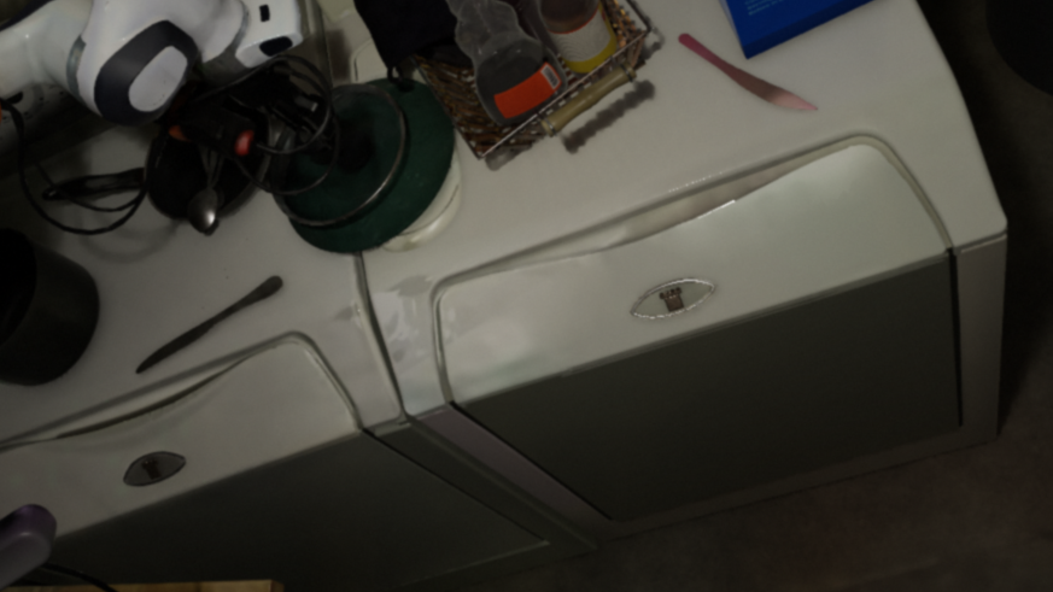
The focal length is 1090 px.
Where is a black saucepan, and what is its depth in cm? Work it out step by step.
Location: (5, 333)
Edges: (12, 229), (17, 384)
Span in the image = √((17 − 12)² + (384 − 229)²) = 155 px
Physical span ≈ 20.3 cm
Depth = focal length × physical span / span in the image = 1090 × 20.3 / 155 = 142.8 cm
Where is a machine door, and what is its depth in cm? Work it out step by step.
Location: (768, 285)
Edges: (461, 408), (950, 275)
Span in the image = √((950 − 461)² + (408 − 275)²) = 507 px
Physical span ≈ 55.8 cm
Depth = focal length × physical span / span in the image = 1090 × 55.8 / 507 = 120.0 cm
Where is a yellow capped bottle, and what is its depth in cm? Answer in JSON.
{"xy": [516, 64], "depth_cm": 120.3}
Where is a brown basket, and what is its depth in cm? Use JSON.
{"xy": [574, 105], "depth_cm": 110.4}
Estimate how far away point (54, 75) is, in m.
1.054
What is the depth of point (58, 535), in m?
1.451
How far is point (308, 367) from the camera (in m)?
1.333
